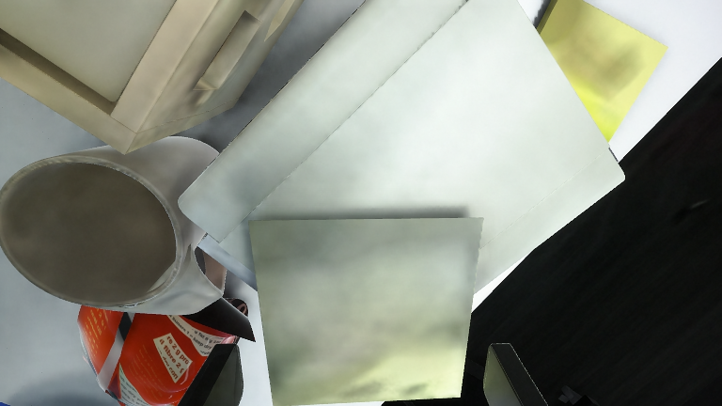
1. If the end effector should aim straight at the spot at [508, 195], what in-plane move is needed?
2.1 inches right, 2.1 inches up
2. Align with the spot at [18, 180]: left or right?
Left
3. how much further does the gripper need to advance to be level with the spot at [508, 195]
0.5 inches
4. Do the fingers need to come up or go down in the wrist cam's view to aim at the spot at [18, 180]?
Up
